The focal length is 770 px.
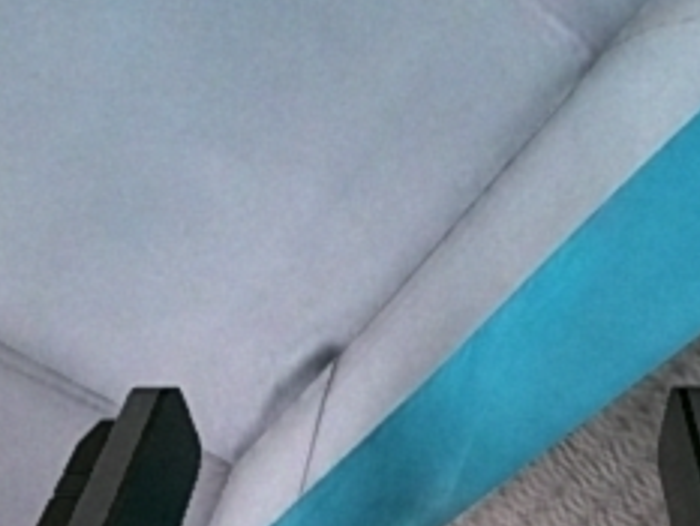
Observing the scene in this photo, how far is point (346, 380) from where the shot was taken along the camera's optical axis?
0.25 m

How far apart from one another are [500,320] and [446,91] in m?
0.09

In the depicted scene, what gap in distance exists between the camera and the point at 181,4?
225mm

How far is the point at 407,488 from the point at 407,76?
11.5 centimetres

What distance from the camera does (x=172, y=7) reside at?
226 mm

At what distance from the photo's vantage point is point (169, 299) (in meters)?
0.28

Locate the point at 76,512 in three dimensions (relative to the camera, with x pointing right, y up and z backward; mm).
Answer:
(-38, -36, -119)

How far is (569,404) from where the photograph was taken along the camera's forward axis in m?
0.13

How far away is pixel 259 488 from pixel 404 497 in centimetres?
12.9

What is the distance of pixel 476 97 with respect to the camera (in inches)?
8.41

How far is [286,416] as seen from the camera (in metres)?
0.29

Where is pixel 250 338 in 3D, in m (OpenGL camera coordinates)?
(-0.031, -0.027, -0.285)

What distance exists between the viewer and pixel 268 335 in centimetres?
28.2

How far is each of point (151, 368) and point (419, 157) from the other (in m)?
0.14

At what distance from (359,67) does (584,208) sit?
8.5 centimetres

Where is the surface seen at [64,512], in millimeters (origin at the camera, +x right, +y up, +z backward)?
(-41, -38, -125)

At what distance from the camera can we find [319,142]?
23.5 cm
